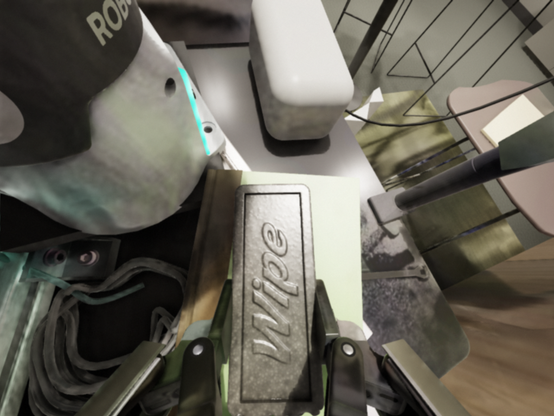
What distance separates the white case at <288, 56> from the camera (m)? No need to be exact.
0.21 metres

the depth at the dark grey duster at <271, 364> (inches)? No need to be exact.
4 inches

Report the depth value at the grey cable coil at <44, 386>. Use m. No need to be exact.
0.15 metres

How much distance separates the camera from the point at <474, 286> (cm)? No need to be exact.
111 centimetres

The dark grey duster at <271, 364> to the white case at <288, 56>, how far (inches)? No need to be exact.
11 inches

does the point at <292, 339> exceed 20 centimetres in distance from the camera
nope

